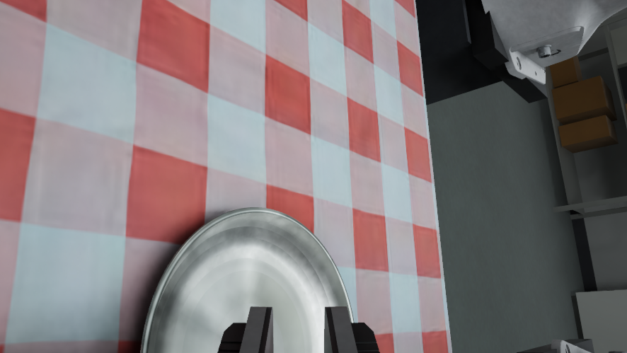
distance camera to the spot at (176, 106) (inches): 9.5
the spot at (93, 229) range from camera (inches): 7.8
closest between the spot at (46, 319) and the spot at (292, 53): spot at (46, 319)
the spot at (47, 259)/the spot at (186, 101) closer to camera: spot at (47, 259)
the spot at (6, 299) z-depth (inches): 6.6
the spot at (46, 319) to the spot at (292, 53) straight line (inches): 8.3
